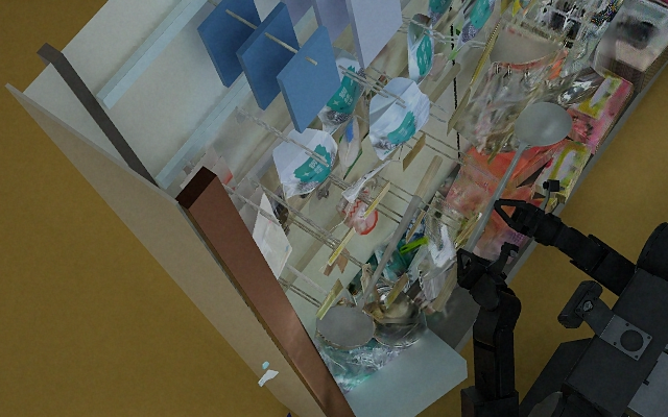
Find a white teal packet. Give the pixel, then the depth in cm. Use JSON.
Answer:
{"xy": [382, 136], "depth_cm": 177.2}

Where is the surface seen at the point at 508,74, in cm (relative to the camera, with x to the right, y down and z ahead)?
(43.4, -33.3, 241.1)

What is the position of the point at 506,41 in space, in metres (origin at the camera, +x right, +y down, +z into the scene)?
(0.453, -0.440, 2.550)

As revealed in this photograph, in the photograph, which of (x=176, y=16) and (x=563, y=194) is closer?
(x=176, y=16)

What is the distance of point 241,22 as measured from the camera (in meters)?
1.57

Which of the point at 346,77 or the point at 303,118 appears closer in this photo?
the point at 303,118

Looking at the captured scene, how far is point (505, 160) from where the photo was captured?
3189 millimetres

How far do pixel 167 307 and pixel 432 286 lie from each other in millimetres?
951

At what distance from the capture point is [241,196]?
65.75 inches

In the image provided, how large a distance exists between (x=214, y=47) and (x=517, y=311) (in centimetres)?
86.5

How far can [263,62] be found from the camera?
1.53 m

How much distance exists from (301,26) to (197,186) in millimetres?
670

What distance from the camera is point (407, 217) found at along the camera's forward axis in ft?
7.16

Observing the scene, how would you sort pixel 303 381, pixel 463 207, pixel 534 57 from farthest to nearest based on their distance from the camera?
pixel 463 207 → pixel 534 57 → pixel 303 381

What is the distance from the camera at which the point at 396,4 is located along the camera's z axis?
162.7 cm

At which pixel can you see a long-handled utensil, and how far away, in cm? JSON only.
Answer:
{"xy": [544, 122], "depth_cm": 208.5}

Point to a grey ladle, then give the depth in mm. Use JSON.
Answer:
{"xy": [353, 334], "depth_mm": 2094}

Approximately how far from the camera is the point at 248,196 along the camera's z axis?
5.658 feet

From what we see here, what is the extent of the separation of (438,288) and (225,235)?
1759 millimetres

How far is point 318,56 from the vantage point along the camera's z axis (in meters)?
1.50
